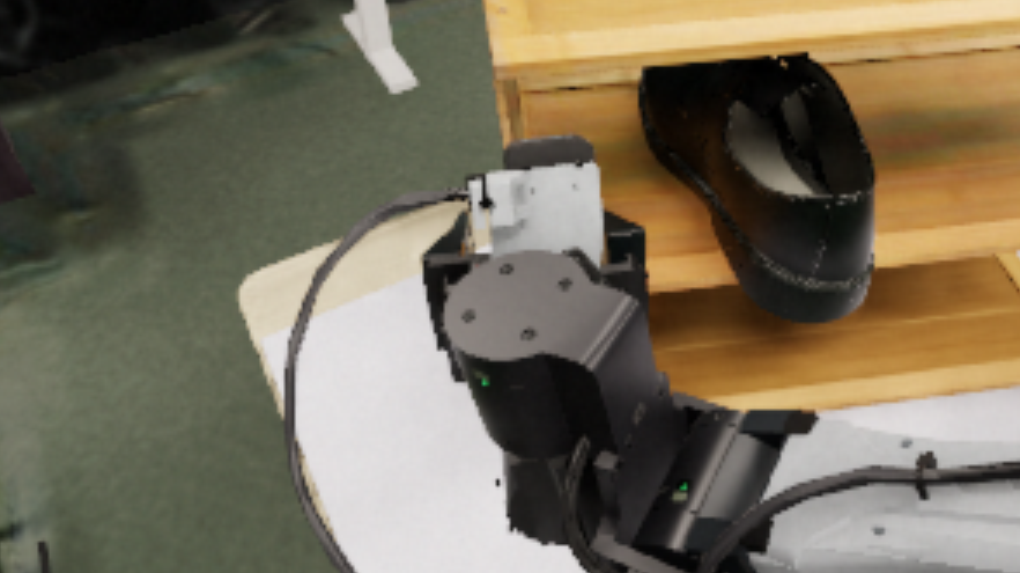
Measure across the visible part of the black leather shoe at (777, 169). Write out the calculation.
Real size ≈ 10.5 cm
Endpoints: (711, 214), (854, 118)
Size in pixels = sqrt((854 - 711)^2 + (214 - 118)^2) = 172 px
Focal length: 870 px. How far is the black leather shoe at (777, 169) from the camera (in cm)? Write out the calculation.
Depth = focal length * real size / size in pixels = 870 * 10.5 / 172 = 53.1 cm
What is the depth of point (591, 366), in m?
0.294
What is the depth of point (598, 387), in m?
0.297
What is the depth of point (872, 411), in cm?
70.0
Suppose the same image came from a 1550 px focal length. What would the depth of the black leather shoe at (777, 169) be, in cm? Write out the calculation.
Depth = focal length * real size / size in pixels = 1550 * 10.5 / 172 = 94.6 cm
